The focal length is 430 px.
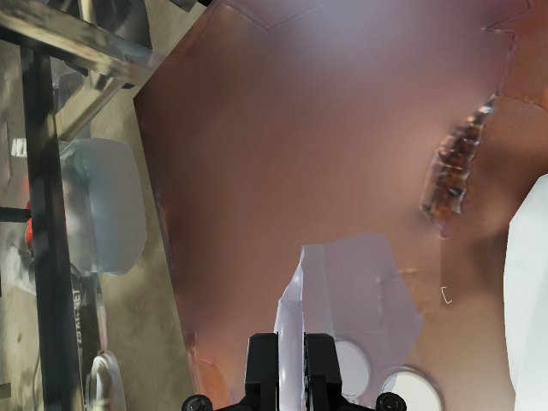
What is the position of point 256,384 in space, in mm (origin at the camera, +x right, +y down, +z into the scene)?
(-5, 46, 111)

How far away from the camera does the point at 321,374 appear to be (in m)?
0.113

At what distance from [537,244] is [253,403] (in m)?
0.213

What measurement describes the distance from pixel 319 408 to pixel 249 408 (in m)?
0.017

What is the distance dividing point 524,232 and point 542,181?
32mm

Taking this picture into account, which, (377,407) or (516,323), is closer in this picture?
(377,407)

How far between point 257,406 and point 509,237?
8.34 inches

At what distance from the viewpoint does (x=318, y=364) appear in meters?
0.116

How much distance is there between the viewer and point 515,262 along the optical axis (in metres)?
0.255

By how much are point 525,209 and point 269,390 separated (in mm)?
214

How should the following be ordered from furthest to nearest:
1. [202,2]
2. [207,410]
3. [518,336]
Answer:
[202,2]
[518,336]
[207,410]

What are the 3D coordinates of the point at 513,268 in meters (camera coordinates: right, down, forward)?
(0.142, 0.037, 0.256)

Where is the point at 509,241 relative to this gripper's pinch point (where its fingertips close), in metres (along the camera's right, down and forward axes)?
(0.137, -0.021, 0.123)

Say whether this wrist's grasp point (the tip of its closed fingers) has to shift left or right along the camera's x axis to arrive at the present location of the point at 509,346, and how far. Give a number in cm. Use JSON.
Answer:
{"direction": "right", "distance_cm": 13.3}

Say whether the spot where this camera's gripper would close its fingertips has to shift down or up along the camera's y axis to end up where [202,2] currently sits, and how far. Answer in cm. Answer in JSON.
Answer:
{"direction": "up", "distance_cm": 47.2}

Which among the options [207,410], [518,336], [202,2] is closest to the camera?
[207,410]

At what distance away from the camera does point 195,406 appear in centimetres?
10.4

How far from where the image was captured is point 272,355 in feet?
0.388

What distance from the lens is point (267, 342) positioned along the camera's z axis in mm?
122

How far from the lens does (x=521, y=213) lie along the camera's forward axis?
256mm

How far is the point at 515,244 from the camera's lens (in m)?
0.256

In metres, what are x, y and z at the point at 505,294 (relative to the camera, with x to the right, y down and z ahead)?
(0.139, 0.053, 0.257)

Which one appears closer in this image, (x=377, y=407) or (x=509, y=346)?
(x=377, y=407)

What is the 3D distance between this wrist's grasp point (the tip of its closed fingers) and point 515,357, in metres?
0.183

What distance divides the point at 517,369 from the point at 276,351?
7.79 inches

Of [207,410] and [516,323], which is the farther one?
[516,323]

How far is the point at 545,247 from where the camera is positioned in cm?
24.6
